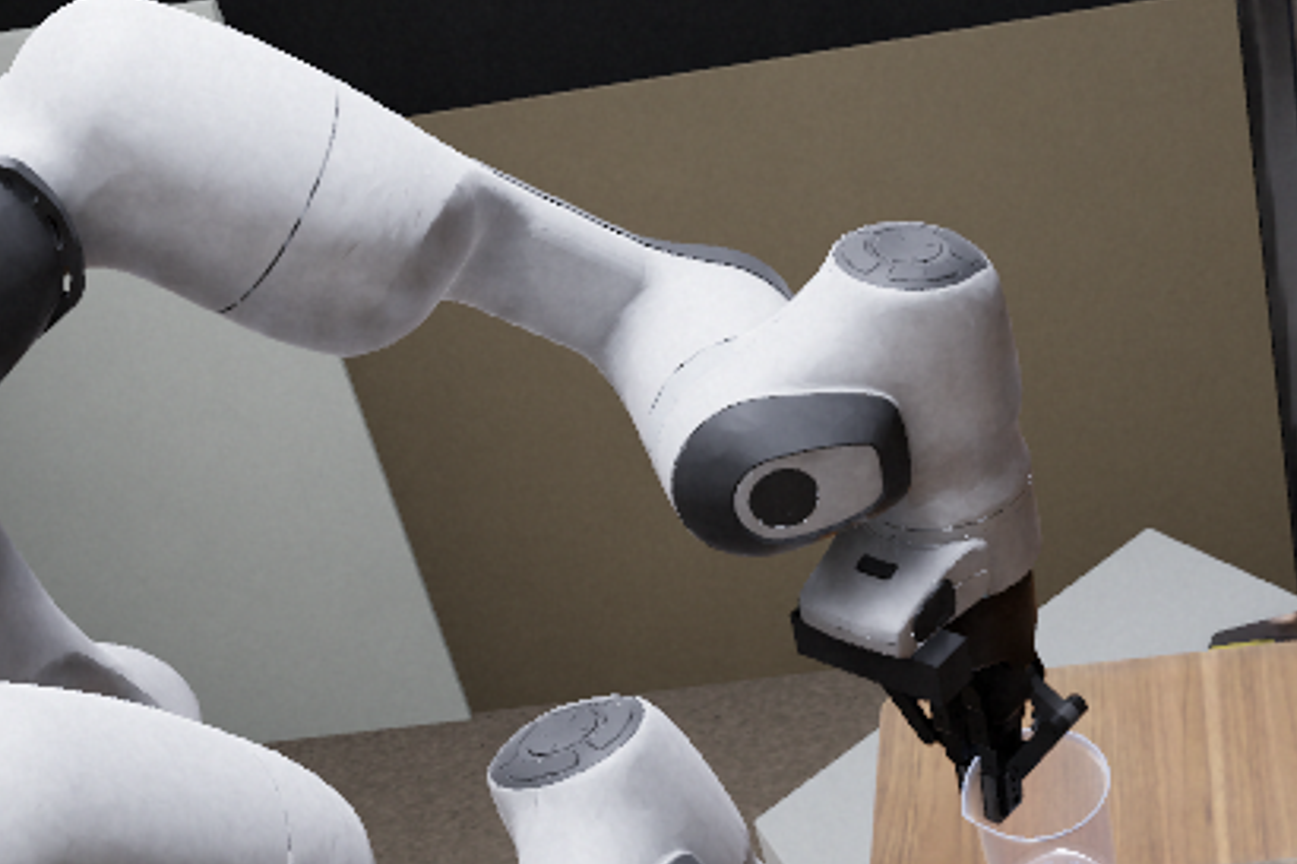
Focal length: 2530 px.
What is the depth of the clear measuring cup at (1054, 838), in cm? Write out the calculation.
True size: about 7.0 cm
Edges: (984, 858), (1113, 822)
Size in pixels = sqrt((1113 - 984)^2 + (858 - 822)^2) = 134 px
Depth = focal length * true size / size in pixels = 2530 * 7.0 / 134 = 132.2 cm
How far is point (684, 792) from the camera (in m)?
1.036
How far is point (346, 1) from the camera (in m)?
2.687
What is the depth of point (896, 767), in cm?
165.0
